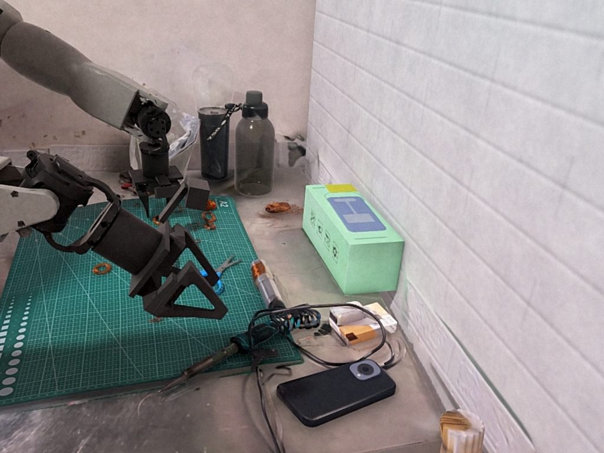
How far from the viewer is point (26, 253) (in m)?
1.069

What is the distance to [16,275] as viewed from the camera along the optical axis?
1003mm

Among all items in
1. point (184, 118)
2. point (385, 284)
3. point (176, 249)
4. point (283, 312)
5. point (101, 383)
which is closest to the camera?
point (176, 249)

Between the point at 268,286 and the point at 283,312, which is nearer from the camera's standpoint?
the point at 283,312

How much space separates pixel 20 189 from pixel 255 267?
0.537m

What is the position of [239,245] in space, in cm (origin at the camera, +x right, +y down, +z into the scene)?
(-13.3, 4.1, 113.4)

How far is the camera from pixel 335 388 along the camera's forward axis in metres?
0.765

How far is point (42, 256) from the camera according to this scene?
1.059 m

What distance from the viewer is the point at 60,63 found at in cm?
104.1

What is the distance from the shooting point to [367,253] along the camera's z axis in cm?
97.4

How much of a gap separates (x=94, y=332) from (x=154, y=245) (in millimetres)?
359

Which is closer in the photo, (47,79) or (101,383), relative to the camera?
(101,383)

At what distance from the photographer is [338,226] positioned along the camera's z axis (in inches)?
40.07

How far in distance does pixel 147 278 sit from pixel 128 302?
0.404 metres

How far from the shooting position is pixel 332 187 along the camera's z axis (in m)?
1.185

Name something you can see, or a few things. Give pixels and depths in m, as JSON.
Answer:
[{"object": "black phone", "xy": [345, 392], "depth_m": 0.759}, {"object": "grey cylinder", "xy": [256, 267], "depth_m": 1.001}, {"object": "white charger block", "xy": [347, 313], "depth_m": 0.885}, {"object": "mint green cardboard box", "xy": [345, 222], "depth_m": 1.033}, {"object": "tall dark bottle", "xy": [253, 129], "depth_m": 1.304}]

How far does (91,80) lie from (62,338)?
50.4 centimetres

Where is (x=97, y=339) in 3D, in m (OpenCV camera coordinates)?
(-0.323, 0.178, 0.844)
